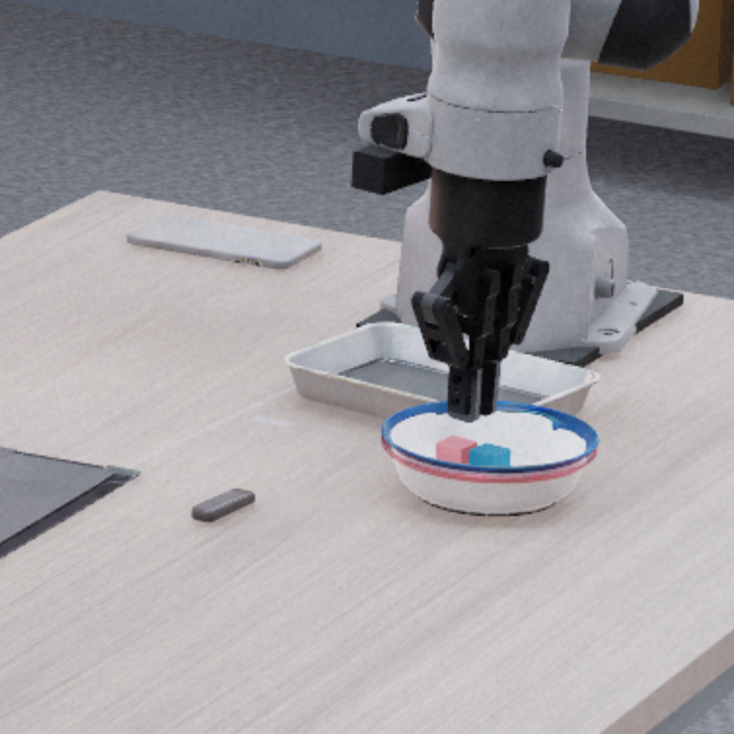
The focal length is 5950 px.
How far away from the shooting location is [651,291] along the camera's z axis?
4.363m

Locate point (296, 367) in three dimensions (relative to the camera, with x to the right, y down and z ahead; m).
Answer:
(-0.048, 0.000, 4.094)

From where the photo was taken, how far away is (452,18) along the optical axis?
3812mm

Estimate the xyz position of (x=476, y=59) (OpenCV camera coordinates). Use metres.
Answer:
(0.070, -0.197, 3.813)

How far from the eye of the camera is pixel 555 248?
421.1 centimetres

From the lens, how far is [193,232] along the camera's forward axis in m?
4.476

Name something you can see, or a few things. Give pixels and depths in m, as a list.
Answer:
- white dish (487,493): 3.871 m
- grey rectangular slab (195,240): 4.457 m
- grey tray (386,339): 4.200 m

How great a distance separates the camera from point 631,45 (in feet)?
12.767

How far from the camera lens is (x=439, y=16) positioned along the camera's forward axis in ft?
12.550

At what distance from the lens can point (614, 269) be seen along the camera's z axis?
14.148 feet

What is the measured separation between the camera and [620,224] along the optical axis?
14.168 feet
